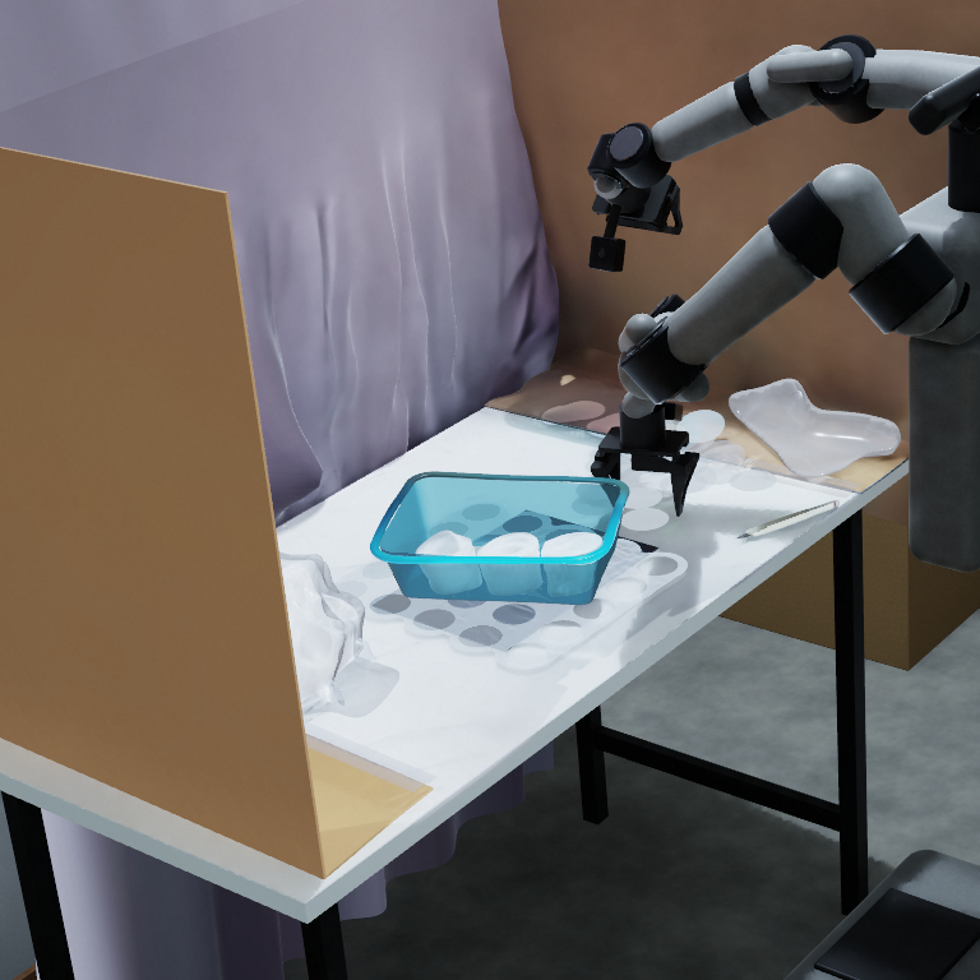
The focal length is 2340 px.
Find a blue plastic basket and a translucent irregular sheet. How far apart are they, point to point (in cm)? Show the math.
Blue plastic basket: at (545, 577), depth ≈ 275.8 cm
Translucent irregular sheet: at (801, 442), depth ≈ 309.2 cm
Difference in the image plane ≈ 38.5 cm
Depth difference = 309.2 - 275.8 = 33.4 cm
Distance = √(difference in the image plane² + depth difference²) = √(38.5² + 33.4²) = 51.0 cm
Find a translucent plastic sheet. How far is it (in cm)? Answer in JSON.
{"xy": [378, 601], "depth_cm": 283.6}
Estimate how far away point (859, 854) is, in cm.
336.0
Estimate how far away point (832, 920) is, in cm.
341.2
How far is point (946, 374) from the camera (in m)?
2.543
